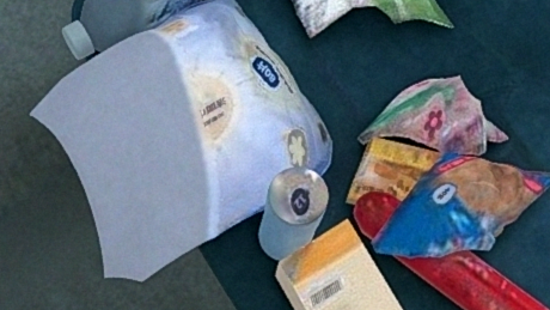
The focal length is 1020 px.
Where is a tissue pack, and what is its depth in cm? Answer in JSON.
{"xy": [189, 86], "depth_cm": 97.4}
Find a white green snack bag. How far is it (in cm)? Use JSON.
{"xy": [321, 0], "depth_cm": 107.7}
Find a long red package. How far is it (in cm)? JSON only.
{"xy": [482, 281], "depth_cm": 94.7}
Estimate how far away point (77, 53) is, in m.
1.028
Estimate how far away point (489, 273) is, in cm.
95.4
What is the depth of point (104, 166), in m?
0.951
